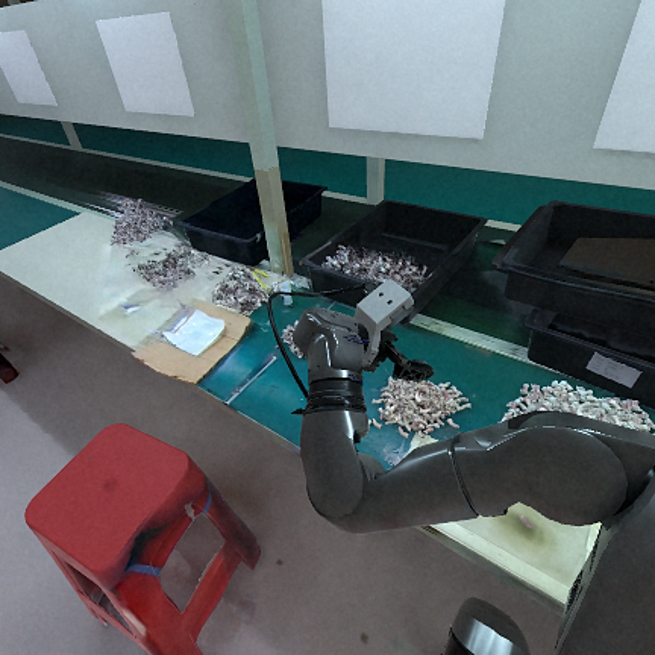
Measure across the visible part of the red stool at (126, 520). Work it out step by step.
Physical size: about 49.2 cm
Edge pixels: (68, 462), (207, 601)
Size in pixels = sqrt((207 - 68)^2 + (601 - 462)^2) = 197 px
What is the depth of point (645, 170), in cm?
57.1
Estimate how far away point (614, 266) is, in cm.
77.7
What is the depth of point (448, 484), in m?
0.326
